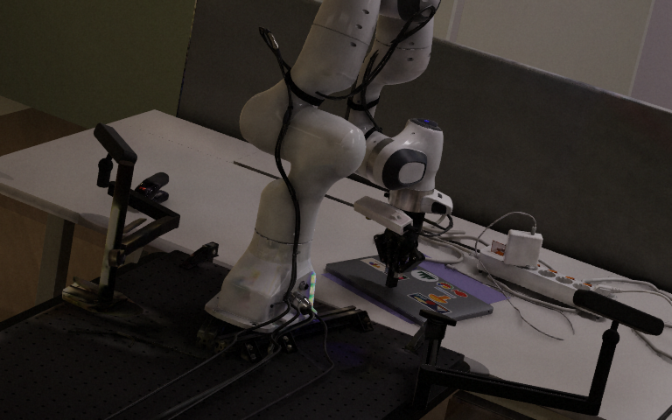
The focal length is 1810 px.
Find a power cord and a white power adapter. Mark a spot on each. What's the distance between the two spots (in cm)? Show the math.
Power cord: at (528, 297), depth: about 386.5 cm
White power adapter: at (522, 248), depth: about 389.2 cm
Difference across the image: about 10.6 cm
Depth difference = 389.2 - 386.5 = 2.7 cm
Distance = sqrt(difference across the image^2 + depth difference^2) = sqrt(10.6^2 + 2.7^2) = 10.9 cm
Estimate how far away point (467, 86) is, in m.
4.206
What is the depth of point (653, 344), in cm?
374.9
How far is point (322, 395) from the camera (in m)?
3.150
